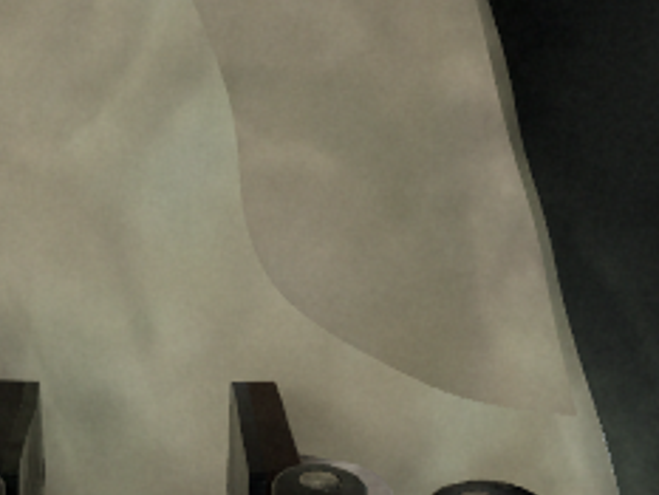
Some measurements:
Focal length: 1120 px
- the point at (445, 479) distance from lens: 223 mm
- camera range to the point at (634, 230): 223 mm
- the point at (493, 60) depth (from camera): 204 mm
- range to the point at (295, 289): 211 mm
